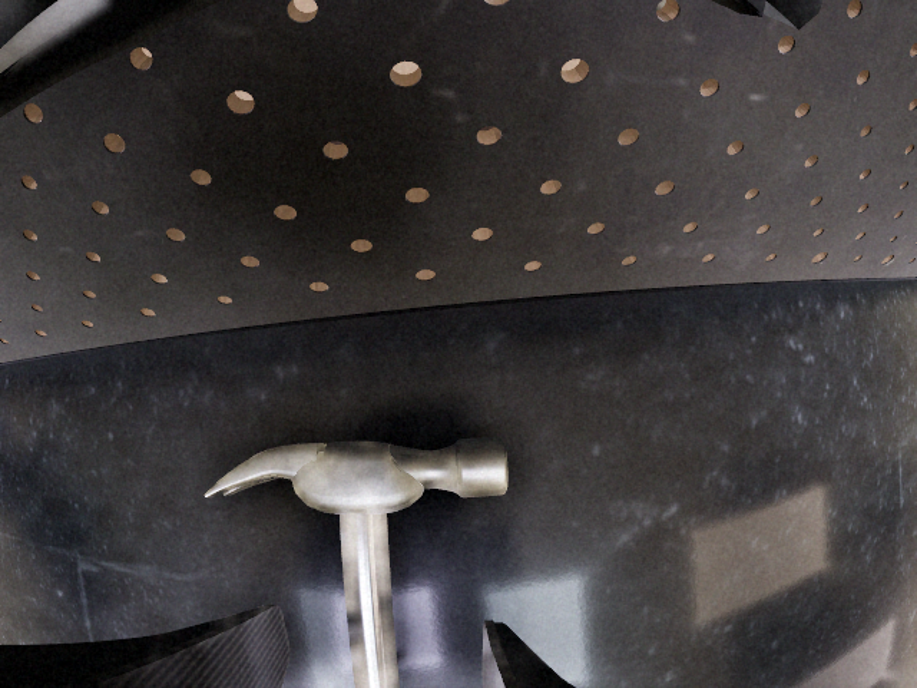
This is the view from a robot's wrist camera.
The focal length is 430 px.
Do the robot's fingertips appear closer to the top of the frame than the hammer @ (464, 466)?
No.
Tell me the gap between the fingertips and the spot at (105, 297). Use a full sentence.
The gap between the jaw tips and the spot at (105, 297) is about 108 mm.
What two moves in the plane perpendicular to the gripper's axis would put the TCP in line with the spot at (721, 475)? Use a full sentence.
To line the gripper up with the spot at (721, 475) in its own frame, it should move 90 mm right and 28 mm up.
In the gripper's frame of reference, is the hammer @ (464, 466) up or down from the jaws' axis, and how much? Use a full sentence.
In the tool frame, the up-or-down offset from the tool line to the hammer @ (464, 466) is 39 mm up.
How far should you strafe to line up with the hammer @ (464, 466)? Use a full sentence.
The side offset from the fingertips to the hammer @ (464, 466) works out to 18 mm right.
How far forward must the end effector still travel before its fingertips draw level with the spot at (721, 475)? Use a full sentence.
The forward offset of the spot at (721, 475) from the gripper's fingertips along the gripper's pointing direction is 25 mm.
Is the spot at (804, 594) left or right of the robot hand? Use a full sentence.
Measured against the claw, the spot at (804, 594) lies right.
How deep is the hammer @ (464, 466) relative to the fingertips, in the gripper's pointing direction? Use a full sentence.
In the pointing direction, the distance still to close between the jaws and the hammer @ (464, 466) is 11 mm.
